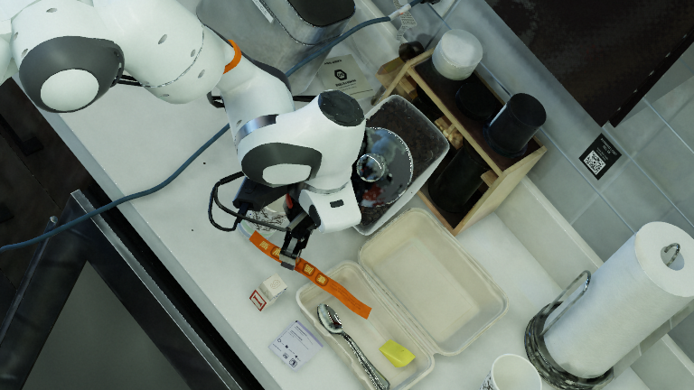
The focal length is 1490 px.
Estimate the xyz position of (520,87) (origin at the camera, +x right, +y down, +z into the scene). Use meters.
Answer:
(0.297, -0.184, 2.539)

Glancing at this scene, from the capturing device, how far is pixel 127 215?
7.857 feet

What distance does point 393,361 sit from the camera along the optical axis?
7.857 feet

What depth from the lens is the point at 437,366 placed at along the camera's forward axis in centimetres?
243.7

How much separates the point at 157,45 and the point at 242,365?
721 mm

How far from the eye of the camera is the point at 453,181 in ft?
8.448

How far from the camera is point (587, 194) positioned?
99.78 inches

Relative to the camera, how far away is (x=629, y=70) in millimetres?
1946

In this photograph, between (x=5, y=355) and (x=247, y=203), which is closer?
(x=247, y=203)

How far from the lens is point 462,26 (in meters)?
2.575

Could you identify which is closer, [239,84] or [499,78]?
[239,84]

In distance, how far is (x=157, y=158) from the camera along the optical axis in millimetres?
2443

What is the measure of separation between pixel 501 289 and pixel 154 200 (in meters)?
0.593

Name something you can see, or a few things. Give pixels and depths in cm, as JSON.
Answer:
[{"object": "orange strip", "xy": [323, 283], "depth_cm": 231.6}, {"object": "dark cable", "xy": [122, 200], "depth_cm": 236.6}, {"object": "paper towel holder", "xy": [577, 382], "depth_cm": 249.3}, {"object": "pale purple packet", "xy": [296, 342], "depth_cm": 234.6}]

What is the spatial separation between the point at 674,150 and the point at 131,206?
2.856 feet

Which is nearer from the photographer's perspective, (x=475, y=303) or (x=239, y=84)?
(x=239, y=84)

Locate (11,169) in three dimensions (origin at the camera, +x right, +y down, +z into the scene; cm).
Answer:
(-59.0, -4.5, 261.8)

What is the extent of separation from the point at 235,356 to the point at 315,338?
0.131 m
